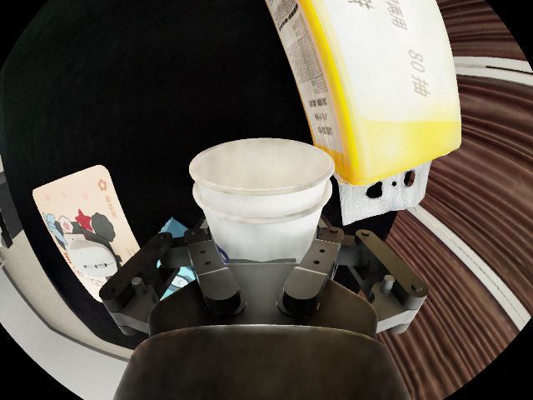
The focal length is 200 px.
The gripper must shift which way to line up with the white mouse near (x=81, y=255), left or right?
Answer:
Left
